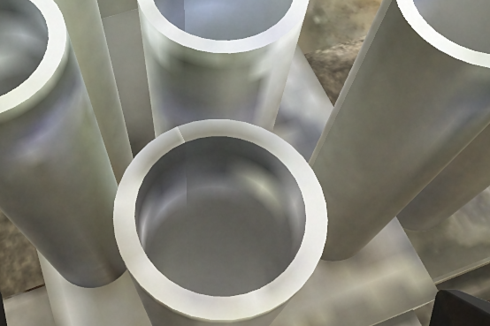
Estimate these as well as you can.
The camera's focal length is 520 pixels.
Could you work out how far sideways the hand needs to shift to line up with the tube located at (232, 216)? -> right: 0.008m
How much further along its pointing direction must the tool tip go to reach the level of the tube located at (232, 216)? -> 0.072m
Right or left: which way to slide the gripper toward pixel (43, 290)? -> left
How far forward is pixel (43, 290), measured from the fingertips along where the gripper points? -> 0.197m
